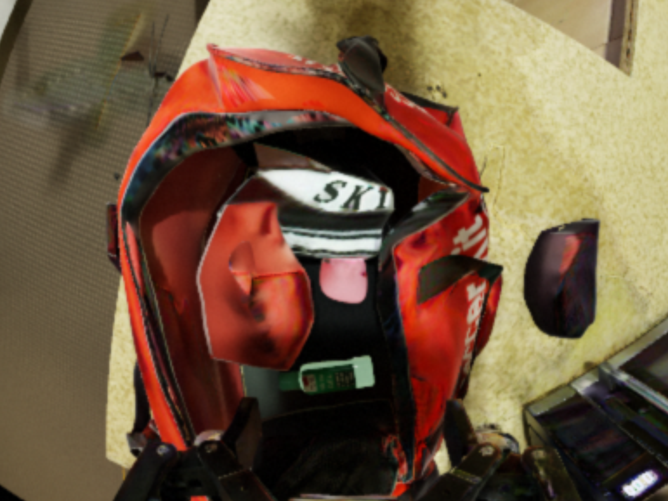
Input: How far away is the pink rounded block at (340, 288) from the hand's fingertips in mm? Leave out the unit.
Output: 175
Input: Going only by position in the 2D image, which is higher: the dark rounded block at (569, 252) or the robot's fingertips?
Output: the dark rounded block at (569, 252)
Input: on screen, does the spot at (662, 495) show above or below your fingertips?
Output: below
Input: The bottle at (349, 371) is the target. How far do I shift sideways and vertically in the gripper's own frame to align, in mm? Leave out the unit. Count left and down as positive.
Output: (9, 111)
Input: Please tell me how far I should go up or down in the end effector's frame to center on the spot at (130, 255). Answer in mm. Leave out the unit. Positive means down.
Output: -62
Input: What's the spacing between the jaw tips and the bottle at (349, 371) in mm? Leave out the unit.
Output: 269
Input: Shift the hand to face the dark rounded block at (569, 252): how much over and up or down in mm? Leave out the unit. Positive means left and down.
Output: (-259, -30)
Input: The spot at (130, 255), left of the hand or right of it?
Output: left
